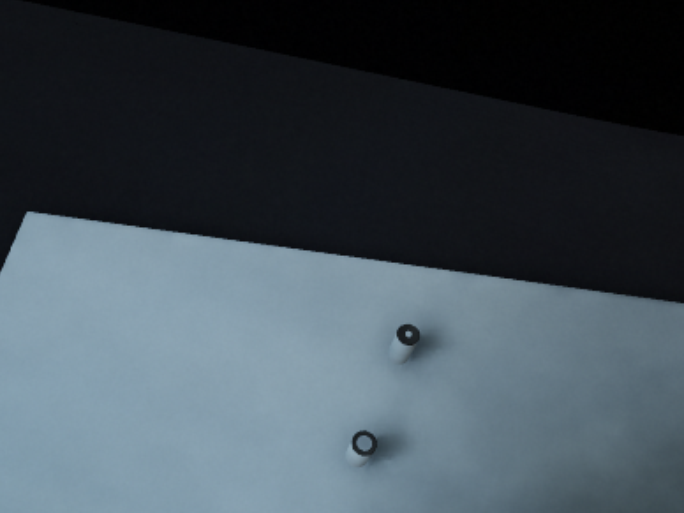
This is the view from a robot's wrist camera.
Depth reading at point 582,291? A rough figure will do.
~9 inches
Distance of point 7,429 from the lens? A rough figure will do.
~7 inches
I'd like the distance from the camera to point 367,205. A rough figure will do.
~10 inches
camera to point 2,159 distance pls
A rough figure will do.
~10 inches
